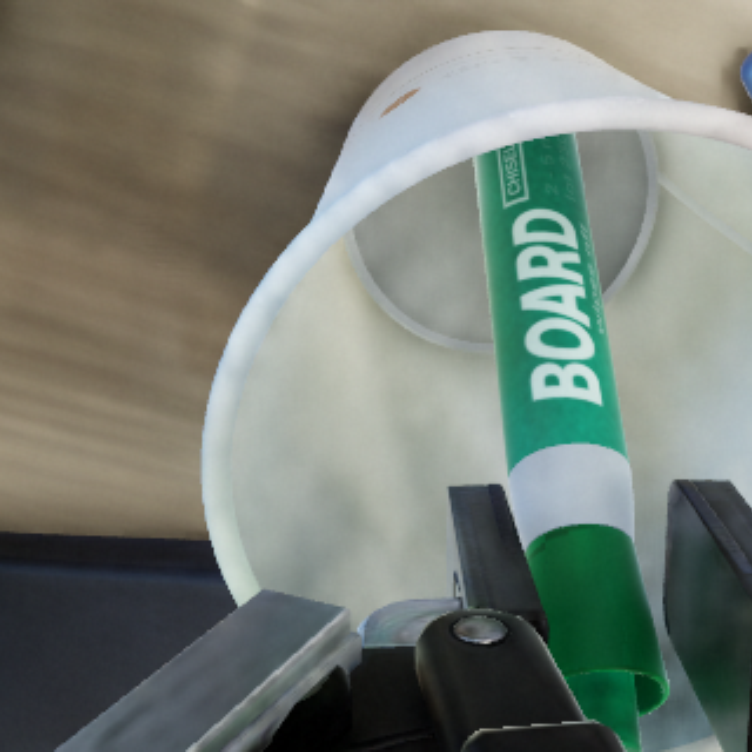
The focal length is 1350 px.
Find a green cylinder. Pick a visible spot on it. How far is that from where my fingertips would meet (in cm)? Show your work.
Where the fingertips would meet: pixel (584, 551), depth ≈ 17.1 cm
Green cylinder: pixel (576, 473), depth ≈ 18.0 cm
Forward = object depth − fingertip depth = 18.0 − 17.1 = 0.9 cm
Right of the fingertips ≈ 0.0 cm
Down from the fingertips ≈ -0.9 cm
Straight-line distance = √(forward² + right² + down²) = √(0.9² + 0.0² + (-0.9)²) = 1.3 cm
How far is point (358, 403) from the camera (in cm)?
22.1
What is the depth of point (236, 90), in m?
0.243
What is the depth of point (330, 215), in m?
0.142
